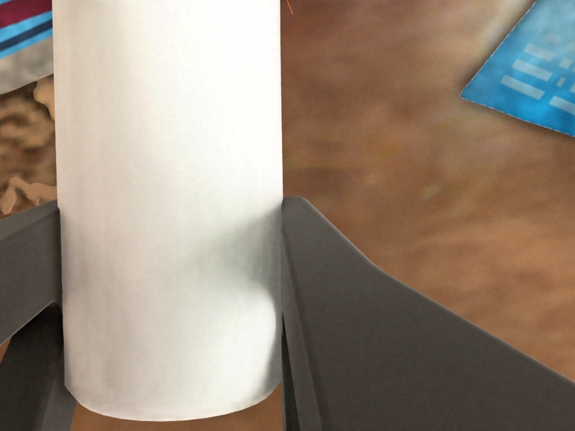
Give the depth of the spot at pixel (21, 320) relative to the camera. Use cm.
Roughly 6.9 centimetres
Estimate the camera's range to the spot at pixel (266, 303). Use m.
Roughly 0.079 metres
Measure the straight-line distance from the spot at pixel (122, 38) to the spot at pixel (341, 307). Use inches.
Roughly 1.6 inches
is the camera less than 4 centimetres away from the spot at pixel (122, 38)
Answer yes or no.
No
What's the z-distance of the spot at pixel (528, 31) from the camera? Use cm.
Roughly 14.7 centimetres
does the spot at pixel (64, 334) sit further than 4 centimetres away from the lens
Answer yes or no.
Yes
